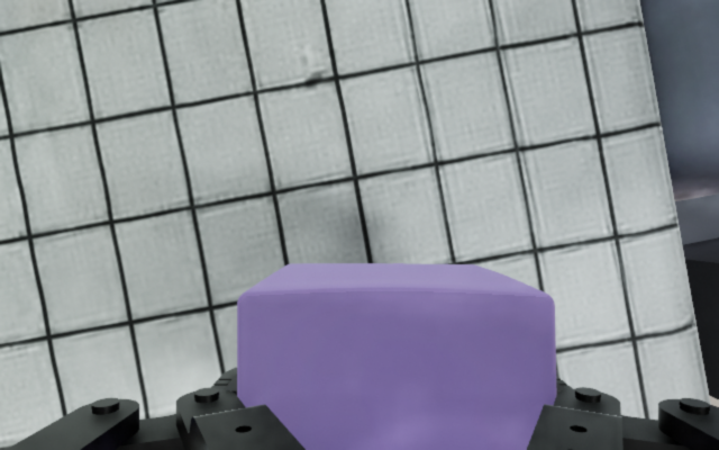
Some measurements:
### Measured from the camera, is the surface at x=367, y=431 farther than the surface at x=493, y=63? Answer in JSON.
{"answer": false}

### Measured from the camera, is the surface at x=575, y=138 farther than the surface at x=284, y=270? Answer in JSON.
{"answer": true}

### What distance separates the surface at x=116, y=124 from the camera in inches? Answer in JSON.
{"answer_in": 8.8}

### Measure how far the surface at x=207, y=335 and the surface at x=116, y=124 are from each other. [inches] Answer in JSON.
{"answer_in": 4.1}

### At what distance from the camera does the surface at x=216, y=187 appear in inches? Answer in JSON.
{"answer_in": 8.8}

